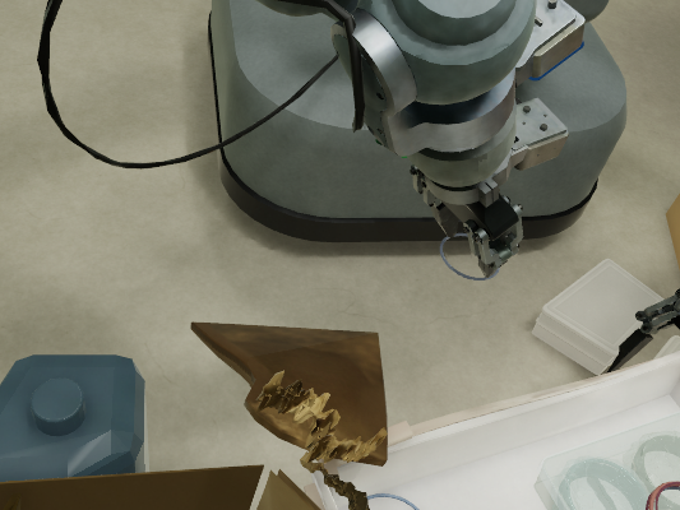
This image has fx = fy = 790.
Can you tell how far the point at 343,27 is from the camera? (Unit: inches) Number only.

15.9

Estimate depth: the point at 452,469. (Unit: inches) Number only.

22.9

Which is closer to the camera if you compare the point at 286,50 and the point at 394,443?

point at 394,443

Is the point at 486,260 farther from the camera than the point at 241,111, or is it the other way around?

point at 241,111

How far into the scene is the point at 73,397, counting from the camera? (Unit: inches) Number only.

21.7

